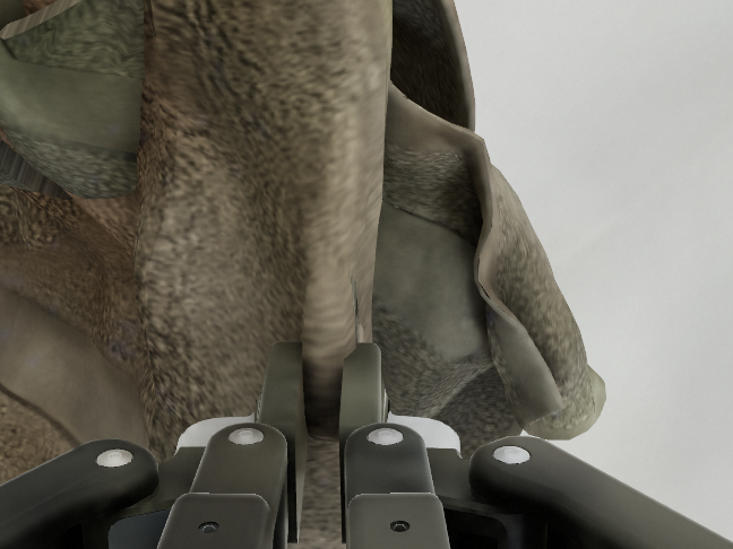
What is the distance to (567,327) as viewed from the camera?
0.976 feet

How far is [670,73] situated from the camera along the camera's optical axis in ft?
3.74

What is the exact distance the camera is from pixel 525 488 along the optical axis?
0.15 meters

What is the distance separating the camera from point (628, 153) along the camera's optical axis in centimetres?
127.2

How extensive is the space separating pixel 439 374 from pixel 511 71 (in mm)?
900

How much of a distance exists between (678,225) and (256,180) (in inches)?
43.87

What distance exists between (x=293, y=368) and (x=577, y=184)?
1.19 metres

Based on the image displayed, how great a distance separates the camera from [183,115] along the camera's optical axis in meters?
0.24

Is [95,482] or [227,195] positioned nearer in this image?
[95,482]

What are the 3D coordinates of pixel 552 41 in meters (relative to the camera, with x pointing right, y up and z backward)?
(0.187, 0.235, -1.118)

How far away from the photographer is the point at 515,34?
111.6cm

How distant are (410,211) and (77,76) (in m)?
0.09

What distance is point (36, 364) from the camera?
1.250 ft

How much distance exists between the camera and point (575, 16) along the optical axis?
1.08 metres

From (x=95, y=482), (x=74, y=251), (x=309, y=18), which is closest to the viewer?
(x=95, y=482)

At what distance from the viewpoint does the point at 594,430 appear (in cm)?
131.3

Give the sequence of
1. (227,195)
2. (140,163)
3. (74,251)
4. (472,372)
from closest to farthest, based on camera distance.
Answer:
(227,195), (140,163), (472,372), (74,251)

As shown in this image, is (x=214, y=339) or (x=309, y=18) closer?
(x=309, y=18)

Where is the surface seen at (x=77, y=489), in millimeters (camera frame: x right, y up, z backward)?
(-39, -29, -149)

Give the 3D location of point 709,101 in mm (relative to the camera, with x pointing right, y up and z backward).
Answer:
(363, 183, -1170)

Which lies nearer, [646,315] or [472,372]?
[472,372]

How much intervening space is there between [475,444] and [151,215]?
159 mm
